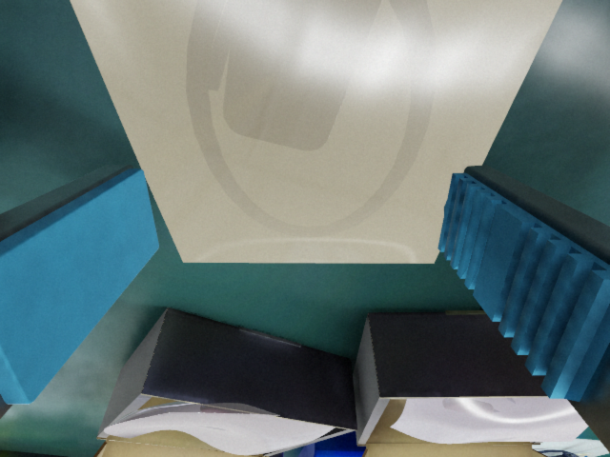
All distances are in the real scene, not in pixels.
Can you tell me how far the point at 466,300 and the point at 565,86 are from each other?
0.304 feet

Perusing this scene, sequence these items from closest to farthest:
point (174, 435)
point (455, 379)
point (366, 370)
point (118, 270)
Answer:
point (118, 270)
point (455, 379)
point (366, 370)
point (174, 435)

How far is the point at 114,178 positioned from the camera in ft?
0.235

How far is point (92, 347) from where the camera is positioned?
17.7 cm

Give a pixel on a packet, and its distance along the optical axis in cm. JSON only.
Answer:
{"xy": [261, 429], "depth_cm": 15.0}

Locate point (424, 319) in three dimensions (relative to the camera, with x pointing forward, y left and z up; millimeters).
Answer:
(146, -52, -40)

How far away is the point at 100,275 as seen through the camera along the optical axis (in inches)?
2.47

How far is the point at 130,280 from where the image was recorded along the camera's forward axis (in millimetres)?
73

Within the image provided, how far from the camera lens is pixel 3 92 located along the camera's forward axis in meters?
0.076

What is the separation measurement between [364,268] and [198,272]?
2.46 inches

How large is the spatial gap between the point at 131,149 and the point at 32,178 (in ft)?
0.106

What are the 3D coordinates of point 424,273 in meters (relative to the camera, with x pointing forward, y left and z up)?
(0.128, -0.046, -0.017)

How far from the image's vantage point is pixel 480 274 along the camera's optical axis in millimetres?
66

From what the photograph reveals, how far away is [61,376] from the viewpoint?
20.9cm

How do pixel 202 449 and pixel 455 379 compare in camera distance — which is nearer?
pixel 455 379

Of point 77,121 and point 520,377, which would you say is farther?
point 520,377

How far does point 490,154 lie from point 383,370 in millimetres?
89

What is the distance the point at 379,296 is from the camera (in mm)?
140
